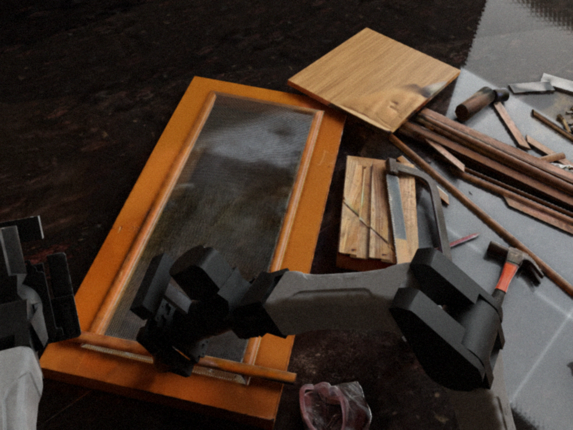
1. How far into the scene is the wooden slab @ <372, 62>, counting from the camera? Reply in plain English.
The depth of the wooden slab @ <372, 62> is 1.55 m.
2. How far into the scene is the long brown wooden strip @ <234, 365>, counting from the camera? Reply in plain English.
The depth of the long brown wooden strip @ <234, 365> is 0.96 m.
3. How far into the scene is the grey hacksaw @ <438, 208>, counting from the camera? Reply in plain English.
The depth of the grey hacksaw @ <438, 208> is 1.26 m.
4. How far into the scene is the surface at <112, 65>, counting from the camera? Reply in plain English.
The depth of the surface at <112, 65> is 1.57 m.
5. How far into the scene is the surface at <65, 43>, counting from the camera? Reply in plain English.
The depth of the surface at <65, 43> is 1.62 m.
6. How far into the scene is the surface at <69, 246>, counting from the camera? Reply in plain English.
The depth of the surface at <69, 246> is 1.17 m.
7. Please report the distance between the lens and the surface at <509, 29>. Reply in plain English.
From the viewpoint of this photo, the surface at <509, 29> is 1.82 m away.
